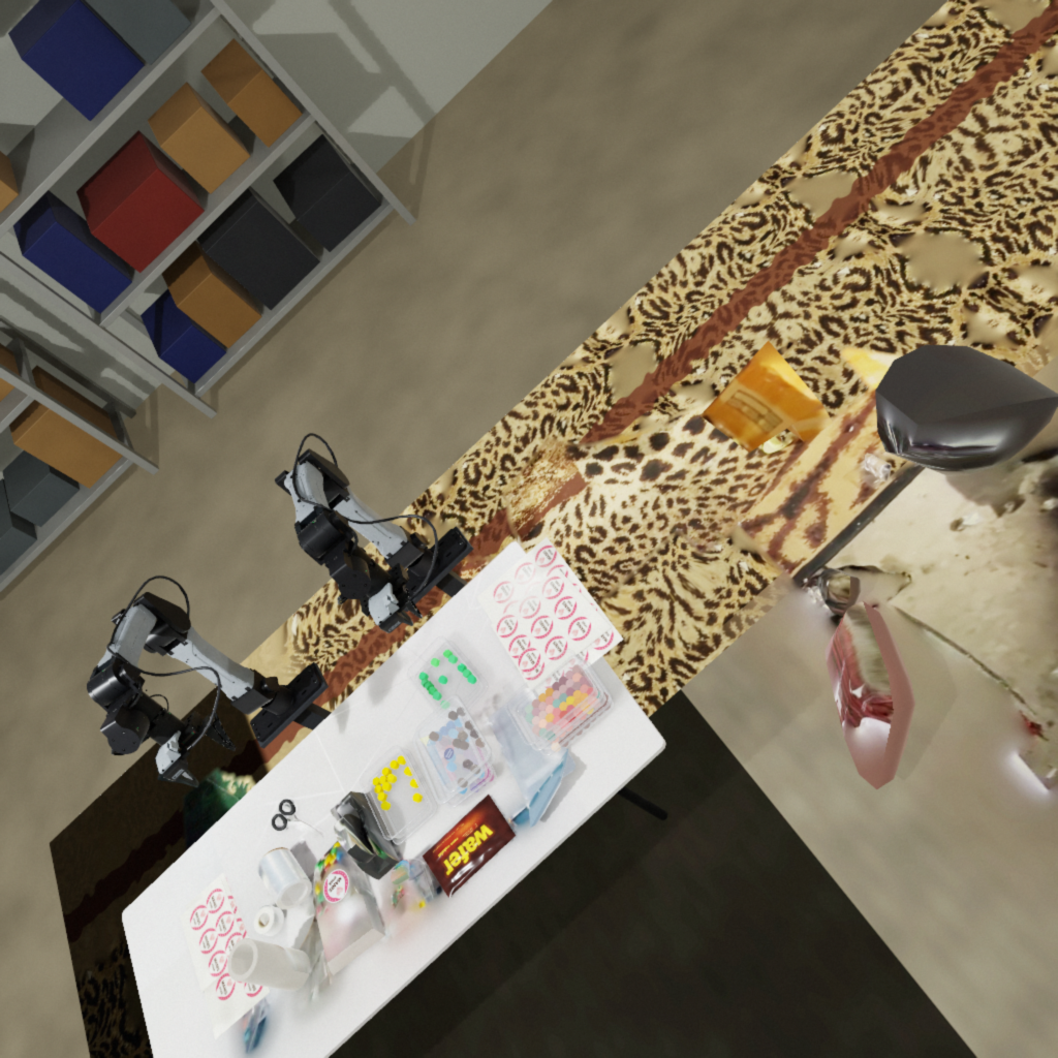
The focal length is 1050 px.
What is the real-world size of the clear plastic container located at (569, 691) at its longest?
It's 0.6 ft long.

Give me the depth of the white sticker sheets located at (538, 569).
It's about 7.3 ft away.

